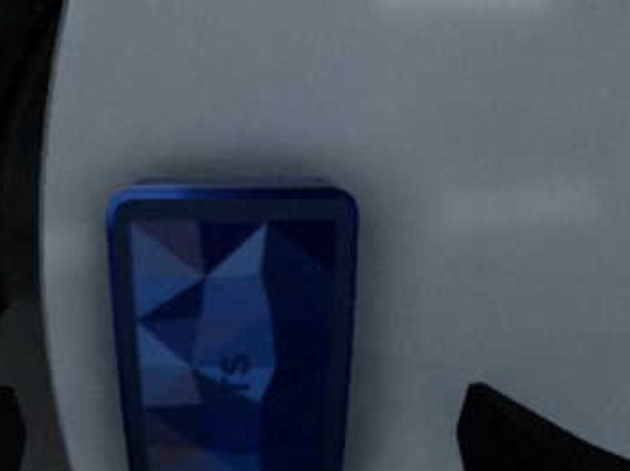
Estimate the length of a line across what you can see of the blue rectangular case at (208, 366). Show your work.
True size ≈ 4.7 cm
Endpoints: (117, 366), (351, 366)
Size in the image = 351 − 117 = 234 px
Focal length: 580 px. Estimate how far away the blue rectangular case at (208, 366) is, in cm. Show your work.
Distance = focal length × true size / size in the image = 580 × 4.7 / 234 = 11.6 cm
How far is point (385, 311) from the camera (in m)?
0.131
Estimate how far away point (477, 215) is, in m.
0.127
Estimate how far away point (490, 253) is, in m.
0.129
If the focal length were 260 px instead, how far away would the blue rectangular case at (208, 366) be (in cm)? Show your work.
Distance = focal length × true size / size in the image = 260 × 4.7 / 234 = 5.2 cm
